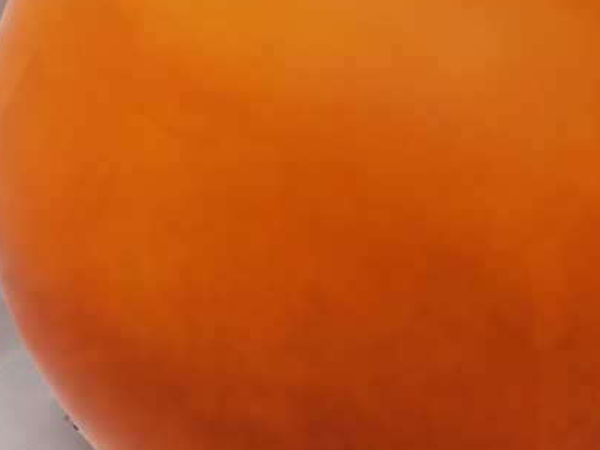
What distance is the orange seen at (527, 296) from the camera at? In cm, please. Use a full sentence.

The distance between the lens and the orange seen at (527, 296) is 11.7 centimetres.

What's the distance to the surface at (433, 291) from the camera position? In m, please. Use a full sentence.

The surface at (433, 291) appears at a camera distance of 0.117 metres.

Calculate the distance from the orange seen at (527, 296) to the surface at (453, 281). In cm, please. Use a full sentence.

distance from the orange seen at (527, 296) to the surface at (453, 281) is roughly 0.6 centimetres

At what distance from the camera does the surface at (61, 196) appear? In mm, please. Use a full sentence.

The camera is separated from the surface at (61, 196) by 127 millimetres.

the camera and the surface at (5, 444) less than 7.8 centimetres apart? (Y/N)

N

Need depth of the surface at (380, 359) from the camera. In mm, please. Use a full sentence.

Looking through the camera, the surface at (380, 359) is about 119 millimetres away.

